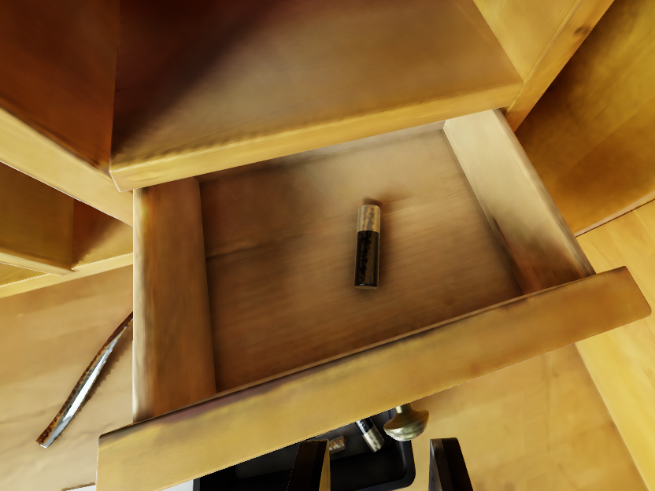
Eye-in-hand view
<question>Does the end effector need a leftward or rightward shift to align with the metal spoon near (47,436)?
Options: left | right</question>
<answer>left</answer>
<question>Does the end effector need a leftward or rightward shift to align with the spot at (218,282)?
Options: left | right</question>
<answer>left</answer>
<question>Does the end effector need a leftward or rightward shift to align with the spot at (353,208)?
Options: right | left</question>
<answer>left</answer>
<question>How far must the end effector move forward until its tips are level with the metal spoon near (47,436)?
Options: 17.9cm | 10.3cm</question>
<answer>17.9cm</answer>
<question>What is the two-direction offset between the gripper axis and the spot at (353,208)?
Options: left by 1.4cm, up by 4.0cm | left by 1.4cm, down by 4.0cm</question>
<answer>left by 1.4cm, up by 4.0cm</answer>
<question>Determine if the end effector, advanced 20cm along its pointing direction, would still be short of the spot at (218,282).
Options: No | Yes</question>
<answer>No</answer>
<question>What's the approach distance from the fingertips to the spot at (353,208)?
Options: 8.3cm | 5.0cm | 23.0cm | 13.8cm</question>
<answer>13.8cm</answer>
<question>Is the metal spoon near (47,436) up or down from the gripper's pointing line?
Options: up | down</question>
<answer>down</answer>
